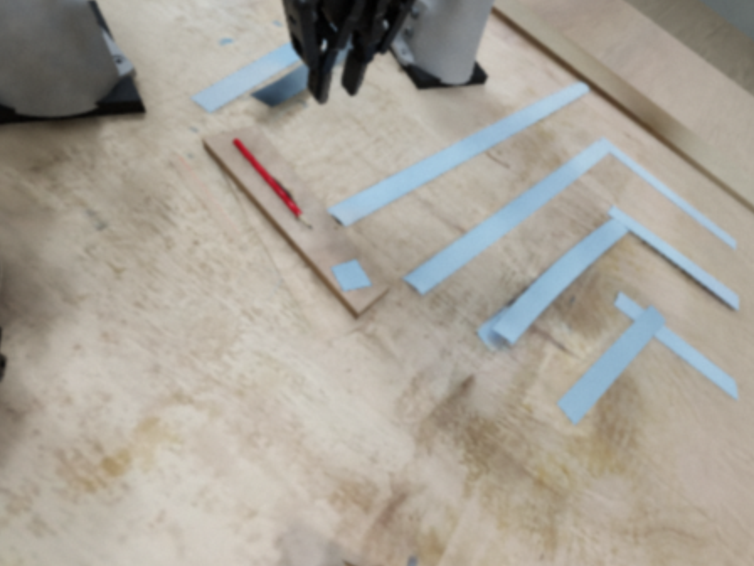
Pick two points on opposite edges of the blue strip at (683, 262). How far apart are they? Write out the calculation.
True size ≈ 29.3 cm
Edges: (610, 208), (738, 303)
Size in the image = √((738 - 610)² + (303 - 208)²) = 159 px
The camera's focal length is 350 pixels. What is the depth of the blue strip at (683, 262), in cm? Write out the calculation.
Depth = focal length × true size / size in the image = 350 × 29.3 / 159 = 64.5 cm
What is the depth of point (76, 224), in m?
0.37
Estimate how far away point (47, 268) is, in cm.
34.4
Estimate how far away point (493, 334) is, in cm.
46.6
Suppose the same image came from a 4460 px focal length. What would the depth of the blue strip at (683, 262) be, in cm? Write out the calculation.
Depth = focal length × true size / size in the image = 4460 × 29.3 / 159 = 821.9 cm
